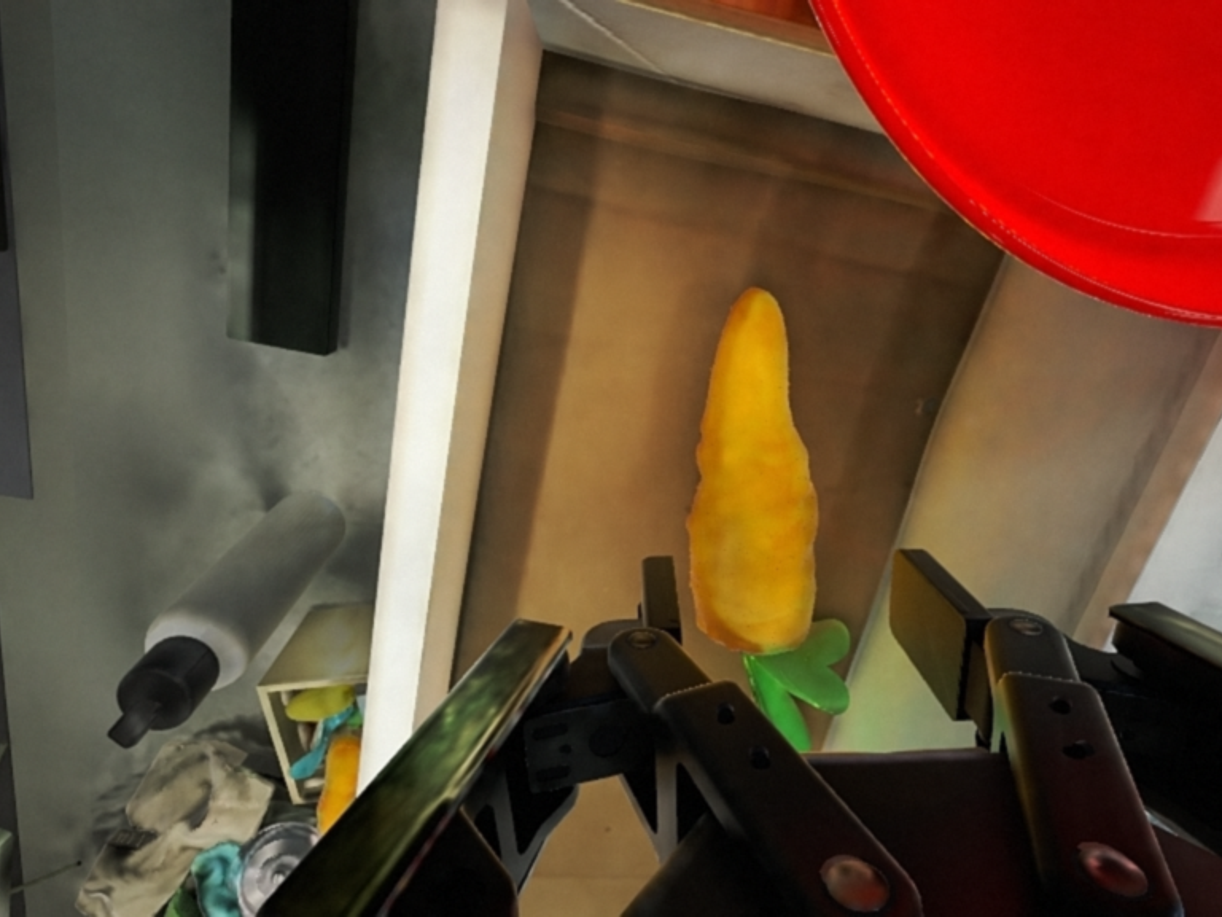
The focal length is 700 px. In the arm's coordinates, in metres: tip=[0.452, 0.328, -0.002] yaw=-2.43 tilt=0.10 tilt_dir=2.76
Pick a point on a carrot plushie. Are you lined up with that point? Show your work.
Carrot plushie: pixel (745, 440)
Spot straight below the gripper: (752, 525)
Error right in the picture: about -0.001 m
Error up in the picture: about 0.022 m
Picture right, in the arm's axes = (cos(yaw), sin(yaw)) = (cos(-2.43), sin(-2.43)) = (-0.757, -0.653)
Picture up, in the arm's axes = (-sin(yaw), cos(yaw)) = (0.653, -0.757)
Move = error right * picture right + error up * picture up = -0.001 * (-0.757, -0.653) + 0.022 * (0.653, -0.757) = (0.015, -0.016) m
Target = tip + move = (0.452, 0.328) + (0.015, -0.016) = (0.467, 0.312) m
Distance to move = sqrt(0.015^2 + (-0.016)^2) = 0.022 m
Lined up (within 0.02 m)? 0.022 >= 0.02, so no
